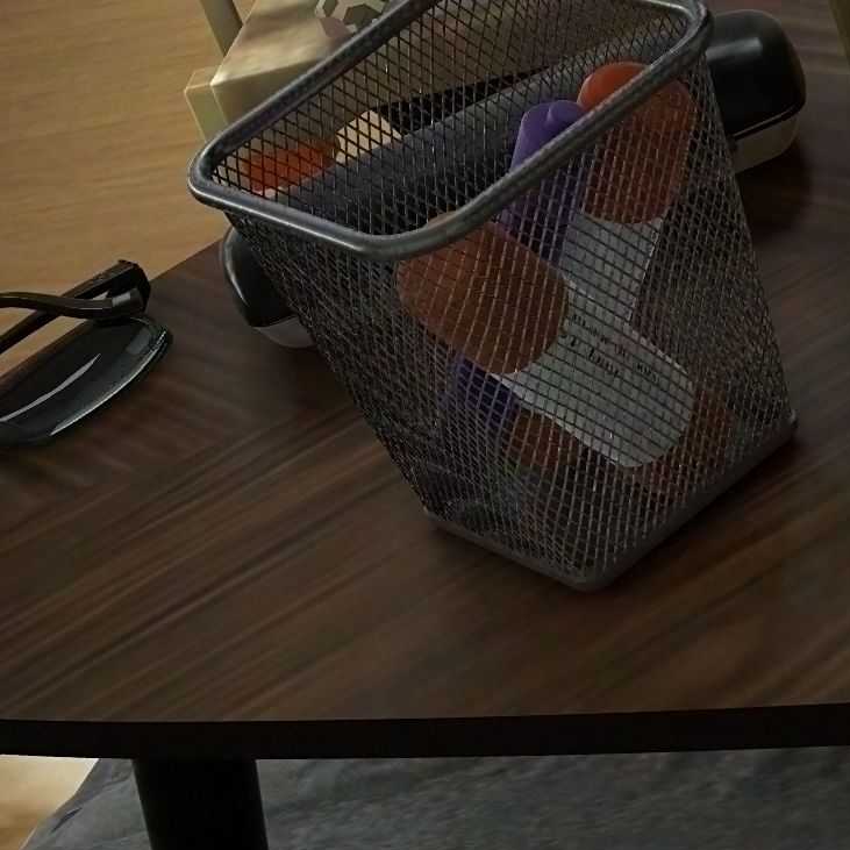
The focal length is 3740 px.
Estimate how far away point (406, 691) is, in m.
0.832
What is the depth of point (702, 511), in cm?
85.0
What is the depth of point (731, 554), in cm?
83.3
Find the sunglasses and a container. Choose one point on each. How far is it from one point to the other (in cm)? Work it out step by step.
Sunglasses: pixel (125, 327), depth ≈ 101.2 cm
Container: pixel (569, 544), depth ≈ 82.7 cm
Difference across the image ≈ 13.3 cm
Depth difference = 101.2 - 82.7 = 18.5 cm
Distance = √(difference across the image² + depth difference²) = √(13.3² + 18.5²) = 22.8 cm
